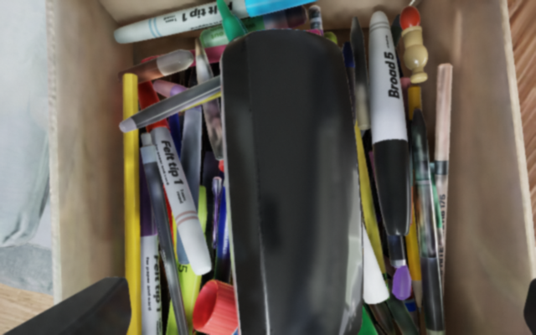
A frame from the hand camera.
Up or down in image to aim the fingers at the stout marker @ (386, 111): up
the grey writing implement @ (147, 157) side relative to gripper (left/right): left
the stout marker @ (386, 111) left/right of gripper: right
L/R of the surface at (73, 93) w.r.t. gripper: left
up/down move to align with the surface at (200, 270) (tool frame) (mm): down by 43
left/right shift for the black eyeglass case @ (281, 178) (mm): left by 6
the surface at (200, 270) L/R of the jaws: left
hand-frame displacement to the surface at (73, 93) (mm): left by 102, then up by 33, then forward by 106
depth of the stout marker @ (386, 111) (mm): 204
